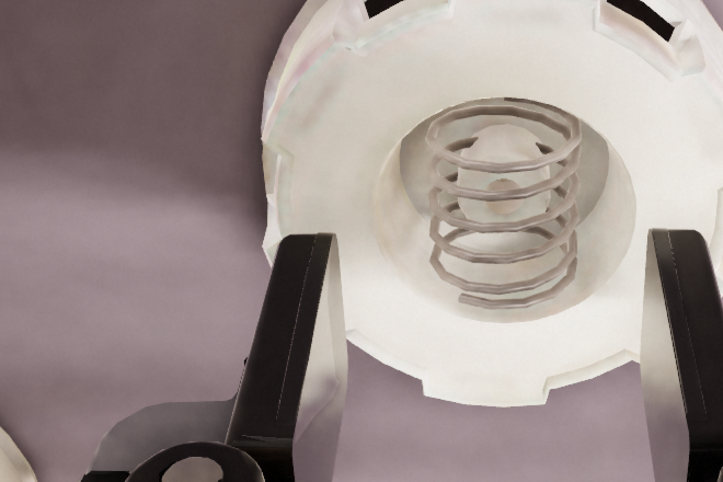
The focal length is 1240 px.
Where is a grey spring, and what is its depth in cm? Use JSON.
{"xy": [482, 288], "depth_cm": 15.2}
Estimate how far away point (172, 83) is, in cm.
16.6
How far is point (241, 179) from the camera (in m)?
0.173
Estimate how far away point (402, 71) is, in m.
0.145
